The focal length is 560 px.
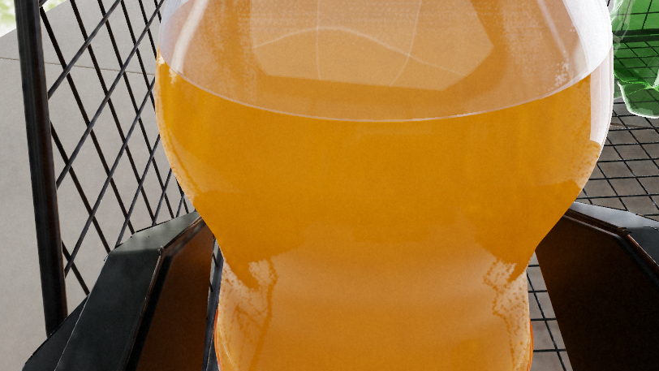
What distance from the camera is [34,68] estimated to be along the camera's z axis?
3.66 inches

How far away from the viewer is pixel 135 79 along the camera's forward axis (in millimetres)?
374

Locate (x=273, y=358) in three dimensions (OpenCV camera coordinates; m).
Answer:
(-0.009, 0.027, 0.088)

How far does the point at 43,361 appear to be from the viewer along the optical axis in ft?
0.217

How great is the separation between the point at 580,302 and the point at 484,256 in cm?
3.1

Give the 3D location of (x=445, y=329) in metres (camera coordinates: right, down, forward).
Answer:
(0.016, 0.020, 0.079)

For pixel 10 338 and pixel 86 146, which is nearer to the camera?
pixel 10 338

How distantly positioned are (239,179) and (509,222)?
0.030 metres

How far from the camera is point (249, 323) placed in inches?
3.55

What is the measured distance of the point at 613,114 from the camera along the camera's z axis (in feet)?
1.014

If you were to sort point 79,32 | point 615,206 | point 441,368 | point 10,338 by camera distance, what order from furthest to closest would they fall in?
point 79,32
point 615,206
point 10,338
point 441,368

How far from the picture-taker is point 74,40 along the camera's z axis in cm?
43.6

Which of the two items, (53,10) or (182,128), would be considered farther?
(53,10)

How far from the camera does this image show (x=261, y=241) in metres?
0.066

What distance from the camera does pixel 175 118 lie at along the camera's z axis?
0.067 metres

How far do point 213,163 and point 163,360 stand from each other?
2.6 centimetres

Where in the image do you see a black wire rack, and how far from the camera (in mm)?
(30,81), 93 mm

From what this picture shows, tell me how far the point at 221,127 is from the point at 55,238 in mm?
51
